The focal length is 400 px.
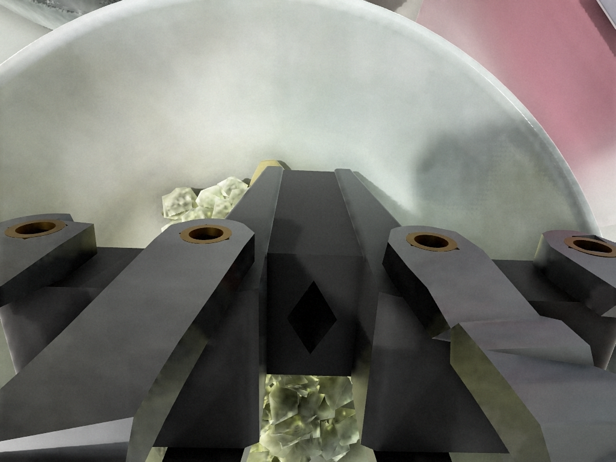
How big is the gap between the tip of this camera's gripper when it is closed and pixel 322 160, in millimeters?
19

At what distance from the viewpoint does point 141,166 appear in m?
0.106

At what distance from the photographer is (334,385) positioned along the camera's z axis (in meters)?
0.099

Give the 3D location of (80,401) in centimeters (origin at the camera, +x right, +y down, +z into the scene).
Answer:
(-1.3, 1.0, 2.3)

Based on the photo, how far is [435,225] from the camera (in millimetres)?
105

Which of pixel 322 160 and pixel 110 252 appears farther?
pixel 322 160

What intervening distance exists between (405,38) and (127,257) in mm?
62

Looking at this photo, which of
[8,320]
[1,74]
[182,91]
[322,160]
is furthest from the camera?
[322,160]

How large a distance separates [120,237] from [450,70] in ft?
0.313

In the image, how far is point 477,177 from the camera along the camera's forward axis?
8.9 centimetres

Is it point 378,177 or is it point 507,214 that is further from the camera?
point 378,177

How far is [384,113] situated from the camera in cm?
9.6

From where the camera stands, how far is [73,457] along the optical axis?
2.1 cm

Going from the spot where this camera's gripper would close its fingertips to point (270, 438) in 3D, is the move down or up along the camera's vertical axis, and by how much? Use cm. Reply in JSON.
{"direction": "down", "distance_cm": 5.8}

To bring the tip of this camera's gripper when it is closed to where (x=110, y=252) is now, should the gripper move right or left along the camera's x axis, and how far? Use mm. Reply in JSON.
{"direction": "left", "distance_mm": 26}

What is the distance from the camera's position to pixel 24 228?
47 millimetres

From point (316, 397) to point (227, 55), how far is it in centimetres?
8.5

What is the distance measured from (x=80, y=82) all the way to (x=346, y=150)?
2.56 inches

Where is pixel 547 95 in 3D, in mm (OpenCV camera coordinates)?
(61, -35, 101)

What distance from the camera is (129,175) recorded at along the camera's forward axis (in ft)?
0.345

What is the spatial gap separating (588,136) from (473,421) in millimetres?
79

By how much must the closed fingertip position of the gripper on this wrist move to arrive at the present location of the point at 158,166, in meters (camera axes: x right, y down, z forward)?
(-0.041, -0.012, 0.001)

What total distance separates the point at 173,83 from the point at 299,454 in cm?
9.6

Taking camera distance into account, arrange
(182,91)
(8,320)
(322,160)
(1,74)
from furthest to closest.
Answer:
(322,160) > (182,91) > (1,74) > (8,320)

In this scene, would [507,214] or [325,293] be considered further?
[507,214]

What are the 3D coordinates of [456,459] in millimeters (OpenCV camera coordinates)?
(33, 51, 88)

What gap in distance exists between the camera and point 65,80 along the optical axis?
0.078m
